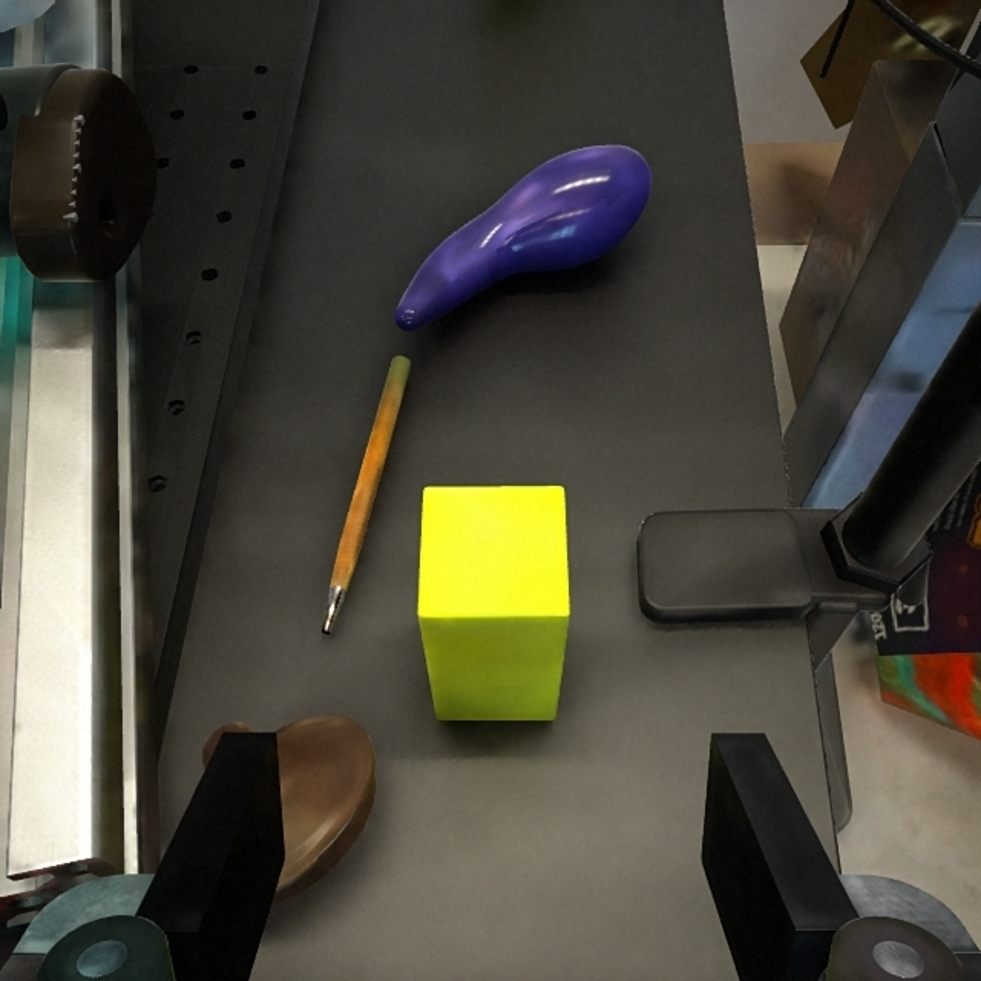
> In this image, is the yellow block narrower than 7 centimeters? (Y/N)
Y.
> Now determine: the orange stick or the purple toy eggplant, which is farther from the camera?
purple toy eggplant
> I want to know how far the purple toy eggplant @ (600, 203) is from the orange stick @ (331, 610). I need it in cm. Round it. Just the number.
14
